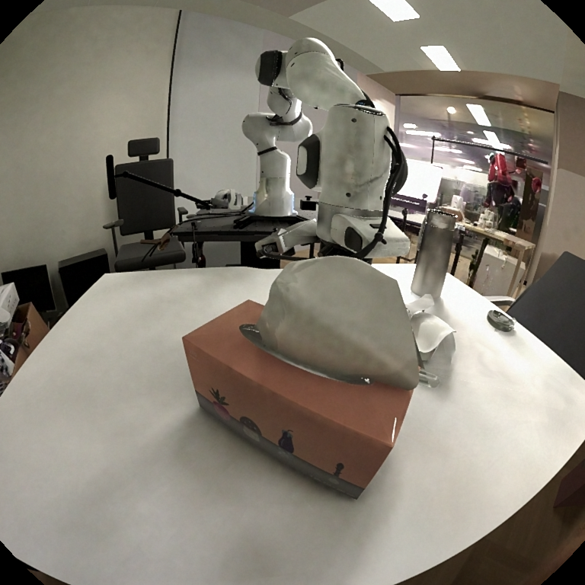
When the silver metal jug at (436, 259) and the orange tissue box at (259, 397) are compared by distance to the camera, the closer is the orange tissue box.
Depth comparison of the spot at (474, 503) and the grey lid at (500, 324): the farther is the grey lid at (500, 324).
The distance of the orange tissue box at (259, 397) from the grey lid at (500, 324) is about 61 centimeters.
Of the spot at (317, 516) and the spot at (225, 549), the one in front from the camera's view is the spot at (225, 549).
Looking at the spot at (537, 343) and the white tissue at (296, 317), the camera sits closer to the white tissue at (296, 317).
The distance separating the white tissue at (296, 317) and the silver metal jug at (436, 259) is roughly 56 centimeters.
